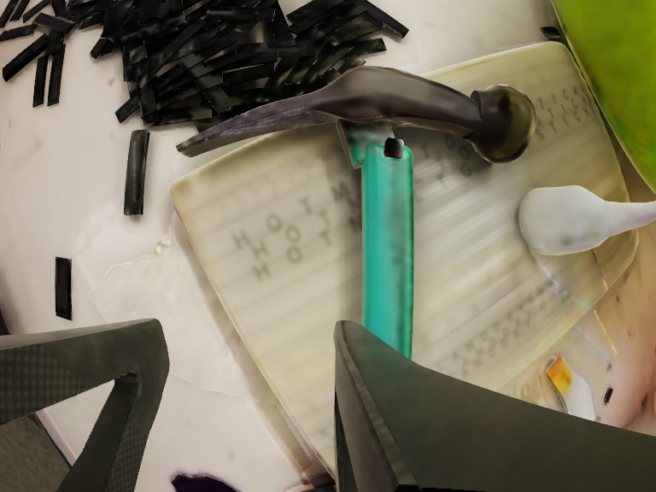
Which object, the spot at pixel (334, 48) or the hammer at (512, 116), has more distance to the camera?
The spot at pixel (334, 48) is the more distant one.

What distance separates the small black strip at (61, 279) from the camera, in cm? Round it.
I'd say 14 centimeters.

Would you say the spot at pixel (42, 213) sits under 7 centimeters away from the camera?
No

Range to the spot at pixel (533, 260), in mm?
I'd say 155 millimeters.

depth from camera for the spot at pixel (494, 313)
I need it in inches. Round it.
Roughly 6 inches from the viewpoint.

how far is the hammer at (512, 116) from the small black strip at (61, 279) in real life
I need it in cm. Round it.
Straight line: 23 centimeters.

